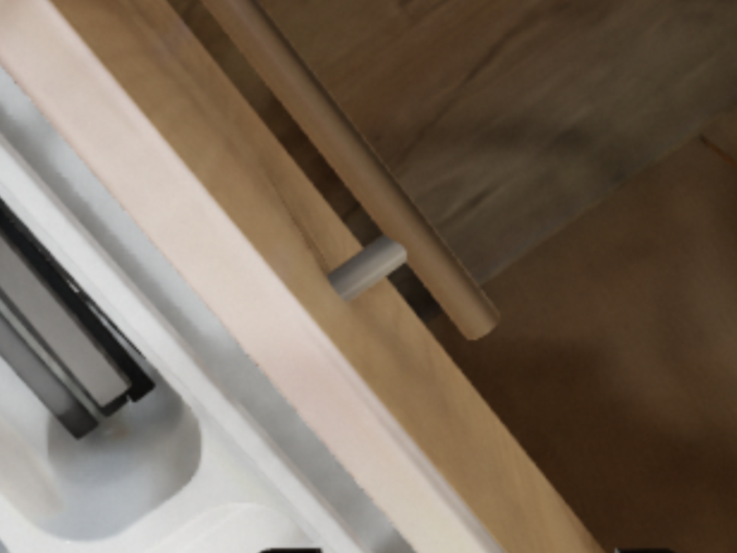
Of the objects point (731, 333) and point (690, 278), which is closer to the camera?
point (731, 333)

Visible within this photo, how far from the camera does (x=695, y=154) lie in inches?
39.33

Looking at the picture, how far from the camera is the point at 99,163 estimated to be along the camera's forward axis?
0.29 m

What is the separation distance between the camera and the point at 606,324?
85.9 cm

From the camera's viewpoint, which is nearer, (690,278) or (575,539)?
(575,539)

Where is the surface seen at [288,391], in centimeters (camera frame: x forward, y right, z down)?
(30.9, -1.9, 2.8)

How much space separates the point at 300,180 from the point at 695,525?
32.7 cm

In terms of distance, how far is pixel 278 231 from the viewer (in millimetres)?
330

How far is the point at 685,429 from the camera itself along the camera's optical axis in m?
0.70

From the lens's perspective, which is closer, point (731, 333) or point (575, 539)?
point (575, 539)

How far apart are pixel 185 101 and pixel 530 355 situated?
0.60 m

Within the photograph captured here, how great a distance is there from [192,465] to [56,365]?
57 mm

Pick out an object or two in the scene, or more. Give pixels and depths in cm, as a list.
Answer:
- knife [128, 360]: 37.9 cm

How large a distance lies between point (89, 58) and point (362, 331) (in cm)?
10.6

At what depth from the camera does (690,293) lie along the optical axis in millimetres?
819

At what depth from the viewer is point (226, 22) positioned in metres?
0.32

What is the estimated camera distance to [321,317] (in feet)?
1.03

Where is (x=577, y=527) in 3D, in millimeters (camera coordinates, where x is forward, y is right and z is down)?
(446, 73, 88)
